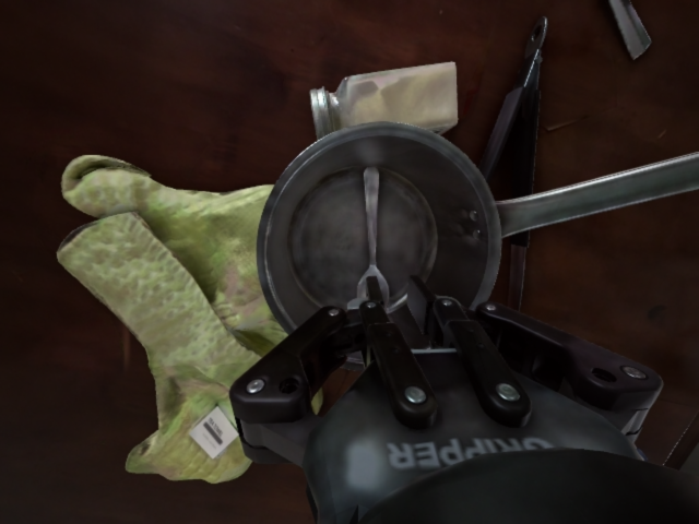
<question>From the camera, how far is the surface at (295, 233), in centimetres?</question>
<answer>It's about 22.0 cm away.</answer>
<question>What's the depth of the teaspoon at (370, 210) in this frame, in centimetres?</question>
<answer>The depth is 21.9 cm.</answer>
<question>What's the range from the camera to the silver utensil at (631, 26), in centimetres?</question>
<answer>20.6 cm.</answer>
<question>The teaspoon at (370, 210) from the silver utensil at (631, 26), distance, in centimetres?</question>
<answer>About 25.5 cm, straight-line.</answer>
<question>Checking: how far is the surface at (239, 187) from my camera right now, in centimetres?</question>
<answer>Its depth is about 22.9 cm.</answer>
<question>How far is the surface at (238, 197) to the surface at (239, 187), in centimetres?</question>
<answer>~1.6 cm</answer>
